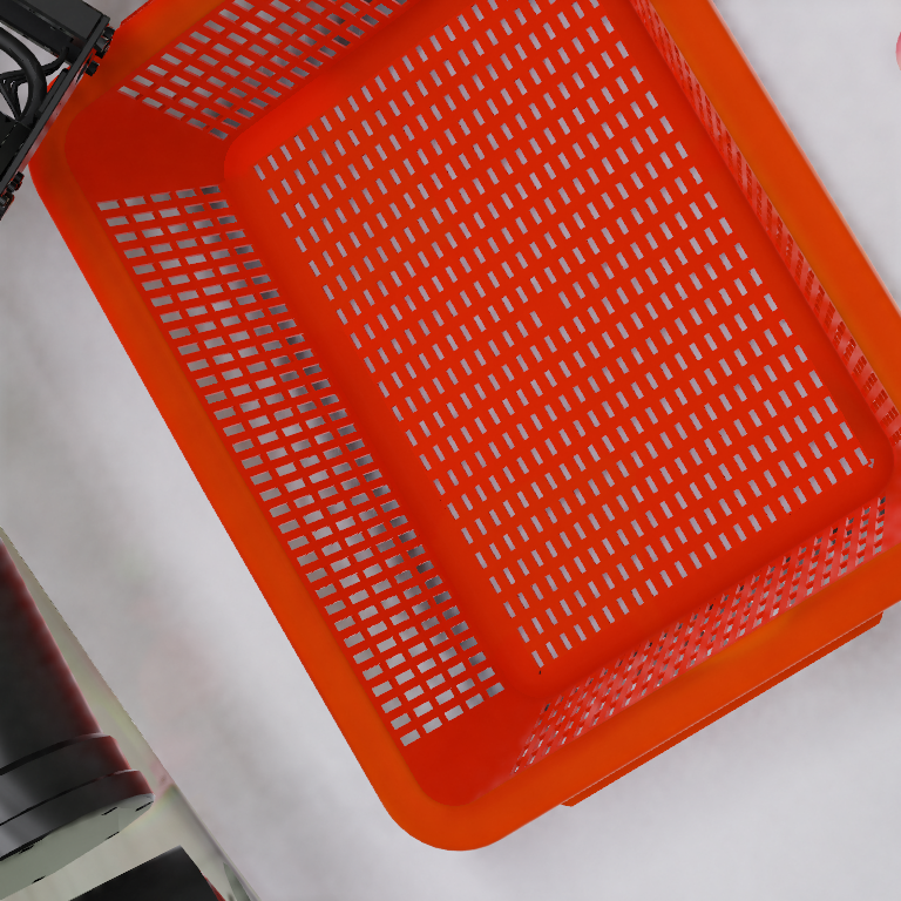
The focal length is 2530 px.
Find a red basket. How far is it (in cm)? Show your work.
Pixel: (697, 86)
Edge pixels: (204, 492), (803, 150)
Span in the image = √((803 - 204)² + (492 - 150)²) = 690 px
Physical span ≈ 25.7 cm
Distance from the camera = focal length × physical span / span in the image = 2530 × 25.7 / 690 = 94.2 cm
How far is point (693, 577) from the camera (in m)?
0.999
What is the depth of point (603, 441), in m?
1.007
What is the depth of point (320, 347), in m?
1.036
